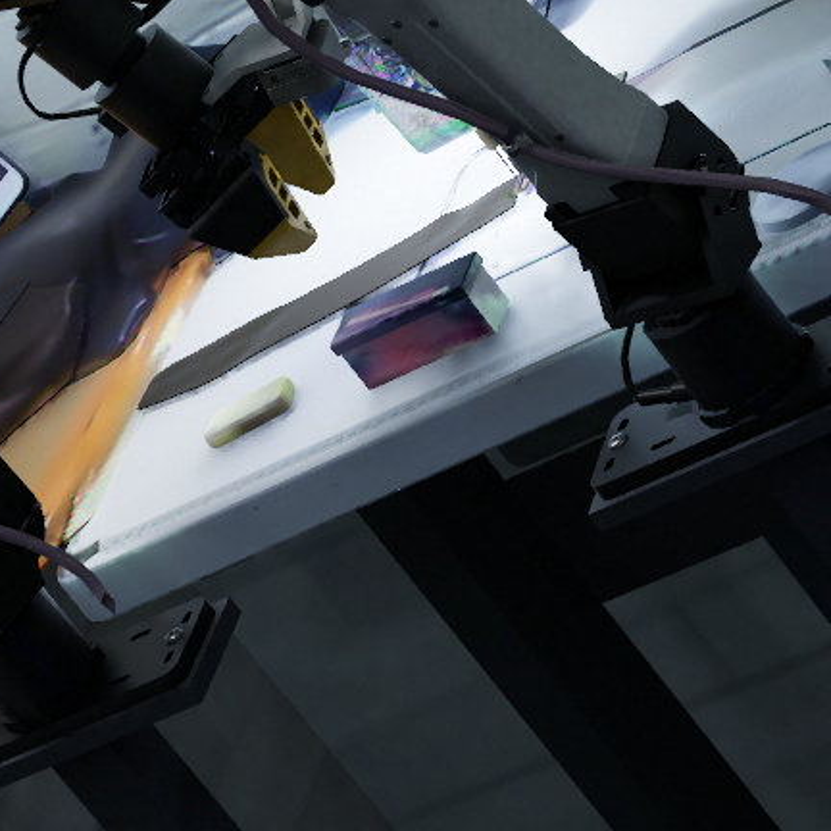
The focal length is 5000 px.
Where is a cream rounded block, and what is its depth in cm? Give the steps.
Position in the image: (243, 408)
Endpoints: (204, 437), (295, 387)
Size in pixels = √((295 - 204)² + (437 - 387)²) = 104 px
Real size ≈ 6.2 cm
Distance = focal length × real size / size in pixels = 5000 × 6.2 / 104 = 298.1 cm
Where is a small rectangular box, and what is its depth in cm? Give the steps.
Position in the image: (381, 368)
Endpoints: (361, 379), (501, 291)
Size in pixels = √((501 - 361)² + (379 - 291)²) = 165 px
Real size ≈ 9.8 cm
Distance = focal length × real size / size in pixels = 5000 × 9.8 / 165 = 297.0 cm
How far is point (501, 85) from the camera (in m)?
2.436
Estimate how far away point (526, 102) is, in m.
2.442
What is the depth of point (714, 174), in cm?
244.9
